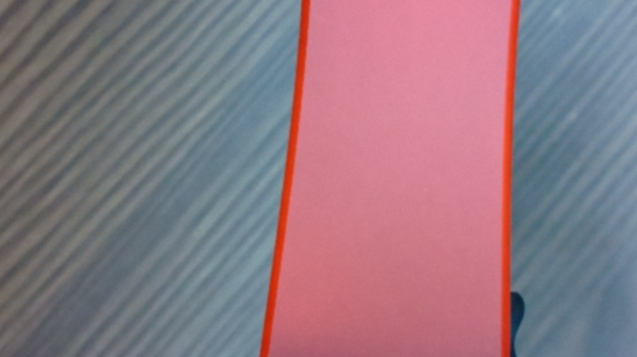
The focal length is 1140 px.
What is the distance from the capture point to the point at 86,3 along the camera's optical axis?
0.27 metres

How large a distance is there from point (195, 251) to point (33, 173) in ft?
0.14

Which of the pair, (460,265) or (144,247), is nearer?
(460,265)

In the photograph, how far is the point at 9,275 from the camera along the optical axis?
0.26m

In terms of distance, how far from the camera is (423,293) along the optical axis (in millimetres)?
90

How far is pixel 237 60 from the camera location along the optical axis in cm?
26.3

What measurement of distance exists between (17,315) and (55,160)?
0.118 ft

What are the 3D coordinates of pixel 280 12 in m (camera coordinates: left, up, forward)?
(0.009, 0.039, 0.265)

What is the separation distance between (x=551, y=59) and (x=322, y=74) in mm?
169

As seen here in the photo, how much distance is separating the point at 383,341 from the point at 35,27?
7.97 inches

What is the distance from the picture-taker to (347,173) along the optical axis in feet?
0.30

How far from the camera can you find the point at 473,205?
3.55 inches

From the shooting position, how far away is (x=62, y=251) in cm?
25.7

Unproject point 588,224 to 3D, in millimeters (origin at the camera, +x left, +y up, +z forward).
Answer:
(-57, -10, 241)

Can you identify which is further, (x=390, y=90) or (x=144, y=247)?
(x=144, y=247)

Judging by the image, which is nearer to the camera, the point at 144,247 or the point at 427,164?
the point at 427,164

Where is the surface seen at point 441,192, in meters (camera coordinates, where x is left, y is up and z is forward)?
(-0.010, -0.001, 0.090)

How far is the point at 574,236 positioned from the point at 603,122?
0.086 ft

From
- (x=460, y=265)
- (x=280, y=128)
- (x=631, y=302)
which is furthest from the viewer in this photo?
(x=280, y=128)

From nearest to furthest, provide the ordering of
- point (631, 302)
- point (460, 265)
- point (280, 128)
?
1. point (460, 265)
2. point (631, 302)
3. point (280, 128)

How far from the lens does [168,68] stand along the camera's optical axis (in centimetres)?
26.5

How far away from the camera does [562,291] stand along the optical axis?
23.8 cm
